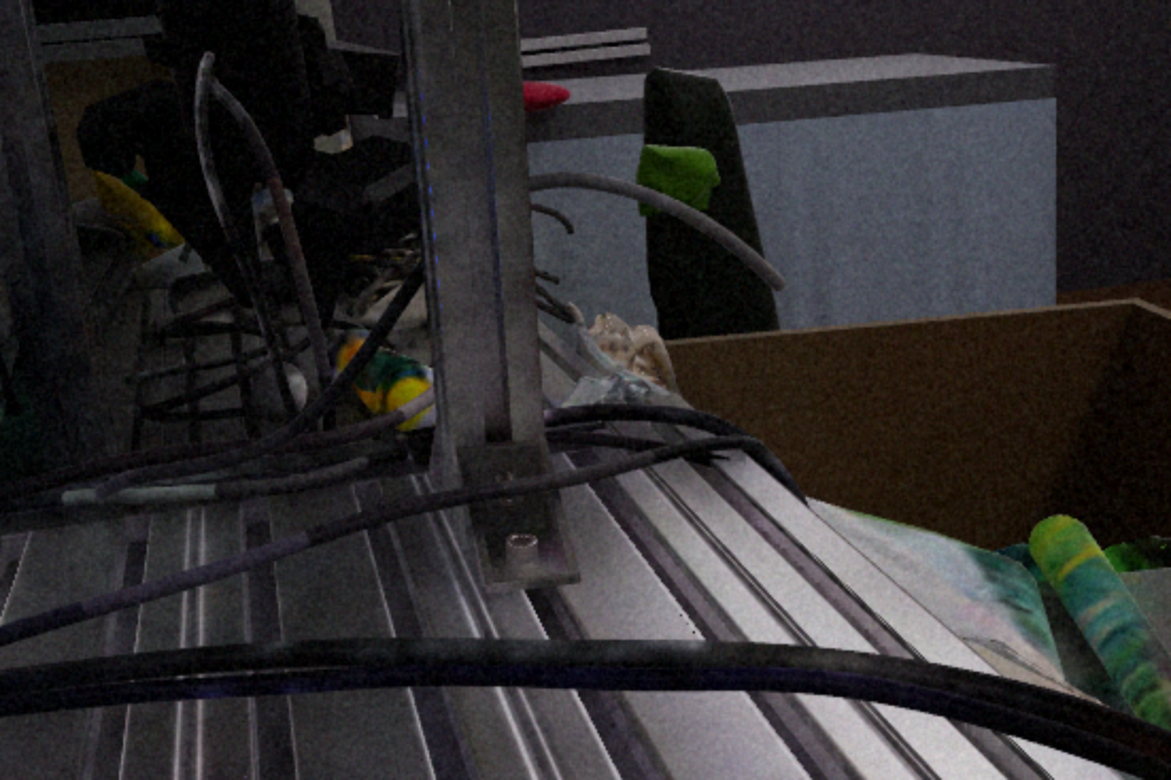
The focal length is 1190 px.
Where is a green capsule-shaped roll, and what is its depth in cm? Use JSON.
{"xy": [1116, 634], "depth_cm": 63.7}
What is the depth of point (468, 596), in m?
0.359
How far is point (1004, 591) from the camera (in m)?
0.632
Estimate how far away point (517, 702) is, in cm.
30.1
